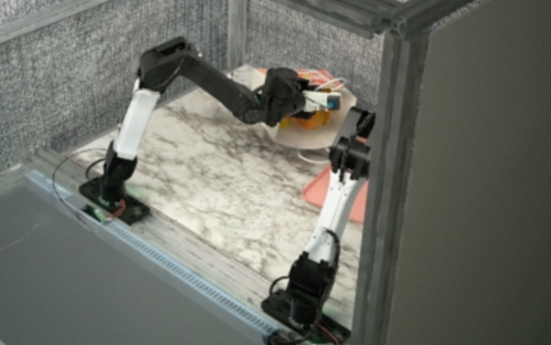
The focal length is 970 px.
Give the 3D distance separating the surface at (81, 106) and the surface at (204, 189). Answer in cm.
45 cm
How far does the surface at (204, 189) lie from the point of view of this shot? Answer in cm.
244 cm, roughly.
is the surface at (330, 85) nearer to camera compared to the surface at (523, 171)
no
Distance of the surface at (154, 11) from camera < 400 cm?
yes
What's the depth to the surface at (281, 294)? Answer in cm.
Close to 211 cm.
